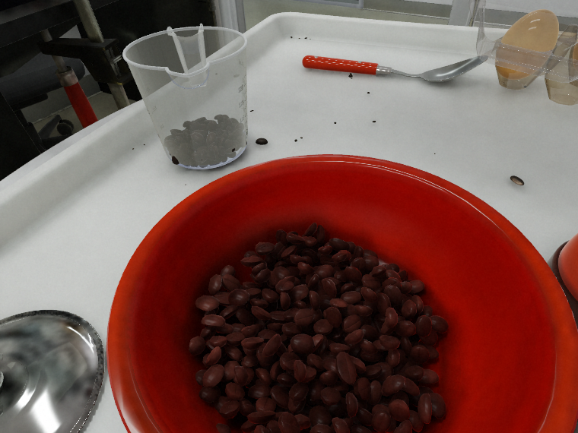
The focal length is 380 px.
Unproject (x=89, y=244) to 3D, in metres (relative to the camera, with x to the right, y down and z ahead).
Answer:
(-0.126, 0.018, 0.238)

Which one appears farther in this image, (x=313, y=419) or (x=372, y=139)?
(x=372, y=139)

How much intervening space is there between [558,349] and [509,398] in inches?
0.95

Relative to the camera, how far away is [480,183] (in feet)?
0.88

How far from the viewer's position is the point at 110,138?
0.29 metres

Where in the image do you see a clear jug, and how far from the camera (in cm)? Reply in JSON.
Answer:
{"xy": [193, 129], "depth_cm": 26.0}

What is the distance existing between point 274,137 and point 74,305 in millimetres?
197

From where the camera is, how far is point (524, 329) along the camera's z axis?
137 millimetres

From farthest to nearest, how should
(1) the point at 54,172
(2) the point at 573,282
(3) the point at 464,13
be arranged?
(3) the point at 464,13
(1) the point at 54,172
(2) the point at 573,282

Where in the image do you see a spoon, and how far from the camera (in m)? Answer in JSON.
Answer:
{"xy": [319, 62], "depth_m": 0.423}

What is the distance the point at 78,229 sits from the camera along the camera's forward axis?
0.817ft

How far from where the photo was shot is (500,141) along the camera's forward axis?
30.6cm

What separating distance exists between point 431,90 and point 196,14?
1705mm

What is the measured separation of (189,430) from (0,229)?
19.2 centimetres

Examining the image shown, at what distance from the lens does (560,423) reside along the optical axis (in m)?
0.10

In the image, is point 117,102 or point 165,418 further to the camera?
point 117,102

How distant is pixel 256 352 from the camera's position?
156mm

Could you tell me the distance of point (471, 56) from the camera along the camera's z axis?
0.44m

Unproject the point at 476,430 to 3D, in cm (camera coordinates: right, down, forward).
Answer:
(6.3, 7.2, 12.7)
